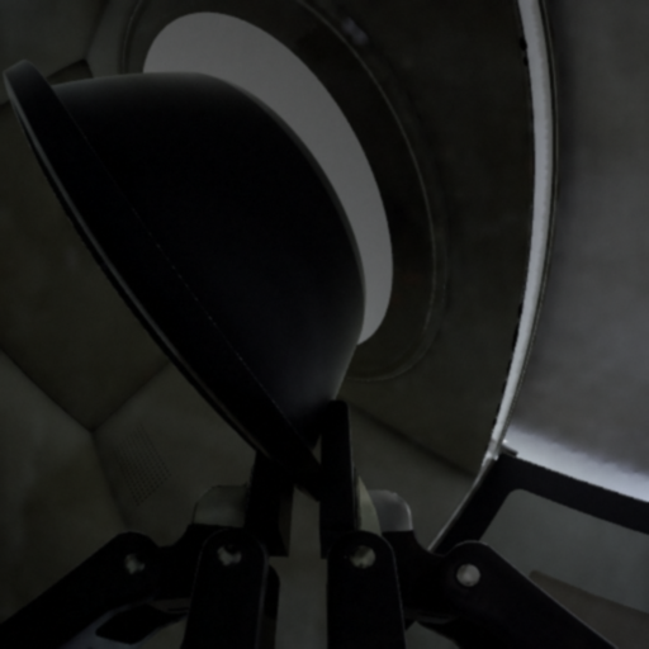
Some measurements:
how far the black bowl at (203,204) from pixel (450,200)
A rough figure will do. 3 inches
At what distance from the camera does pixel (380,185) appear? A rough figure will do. 4 inches
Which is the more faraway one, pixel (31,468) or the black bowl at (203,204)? Pixel (31,468)
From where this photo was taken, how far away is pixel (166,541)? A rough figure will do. 8 inches
